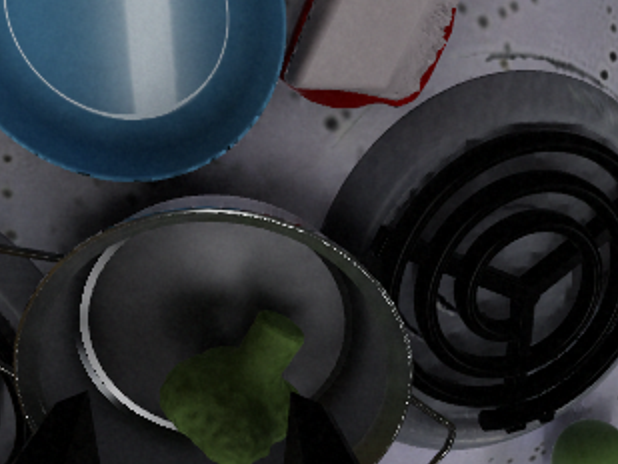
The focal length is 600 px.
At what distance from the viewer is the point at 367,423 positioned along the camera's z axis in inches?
6.22

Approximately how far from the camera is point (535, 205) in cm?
17.8

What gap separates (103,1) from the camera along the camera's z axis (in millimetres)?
131

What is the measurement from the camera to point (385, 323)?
141 mm

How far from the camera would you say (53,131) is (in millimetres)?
133

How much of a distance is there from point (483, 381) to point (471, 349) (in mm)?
16

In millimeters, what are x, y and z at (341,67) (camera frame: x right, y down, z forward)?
(7, -35, 126)

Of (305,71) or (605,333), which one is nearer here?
(305,71)

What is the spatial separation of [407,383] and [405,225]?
4.1 centimetres

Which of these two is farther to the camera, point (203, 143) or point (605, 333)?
point (605, 333)

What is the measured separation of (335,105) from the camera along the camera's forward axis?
14.7cm

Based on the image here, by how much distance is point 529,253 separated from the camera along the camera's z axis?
0.603ft

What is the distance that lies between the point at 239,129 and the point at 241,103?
0.036 ft

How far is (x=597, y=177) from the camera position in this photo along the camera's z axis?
17.8 cm

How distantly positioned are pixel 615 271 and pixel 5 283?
18.7 cm

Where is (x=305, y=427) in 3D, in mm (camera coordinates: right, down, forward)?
(0, 42, 126)
